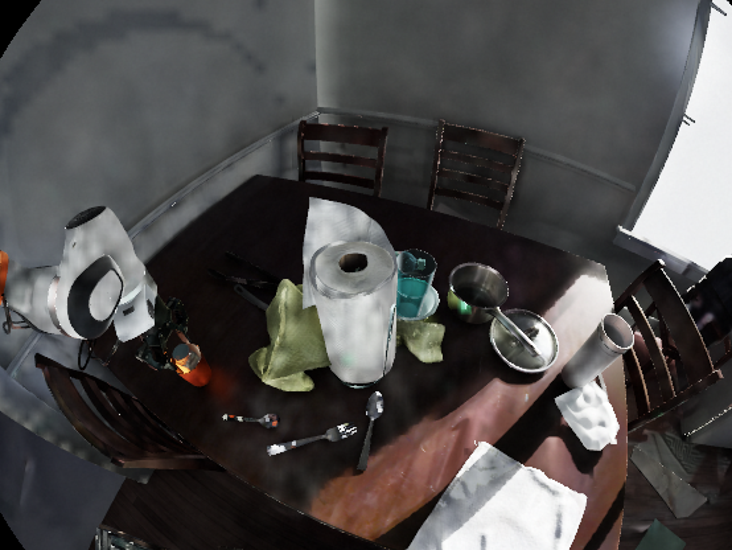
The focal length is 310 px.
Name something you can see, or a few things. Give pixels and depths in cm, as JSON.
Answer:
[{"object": "paper towel roll", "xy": [356, 316], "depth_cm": 43.9}, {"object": "white cloth", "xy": [603, 423], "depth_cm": 48.9}, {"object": "steel saucepan", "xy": [477, 282], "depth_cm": 79.1}, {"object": "chair", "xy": [332, 135], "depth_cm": 128.0}, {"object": "white sheet", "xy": [496, 508], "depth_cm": 41.2}]

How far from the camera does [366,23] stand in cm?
114.4

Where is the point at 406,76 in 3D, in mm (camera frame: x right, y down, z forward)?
(181, -968, 1271)

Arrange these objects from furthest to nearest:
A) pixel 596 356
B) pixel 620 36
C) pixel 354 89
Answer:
pixel 354 89
pixel 620 36
pixel 596 356

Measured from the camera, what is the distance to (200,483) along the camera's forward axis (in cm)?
100.8

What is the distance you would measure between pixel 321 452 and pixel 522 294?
0.665 m

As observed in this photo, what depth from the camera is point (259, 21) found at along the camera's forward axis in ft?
3.044

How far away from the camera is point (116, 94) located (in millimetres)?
580

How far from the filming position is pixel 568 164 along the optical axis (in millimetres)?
1178

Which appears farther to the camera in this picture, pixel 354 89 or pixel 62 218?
pixel 354 89

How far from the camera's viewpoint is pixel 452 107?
50.76 inches

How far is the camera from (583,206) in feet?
4.212

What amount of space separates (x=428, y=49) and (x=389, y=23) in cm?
23.5

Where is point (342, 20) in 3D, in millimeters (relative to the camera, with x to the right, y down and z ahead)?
(-137, -1271, 1169)

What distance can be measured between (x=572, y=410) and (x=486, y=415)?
0.696 feet

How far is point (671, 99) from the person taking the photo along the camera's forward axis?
0.705 metres

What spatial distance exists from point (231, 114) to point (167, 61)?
38.5 centimetres

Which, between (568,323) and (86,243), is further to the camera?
(568,323)
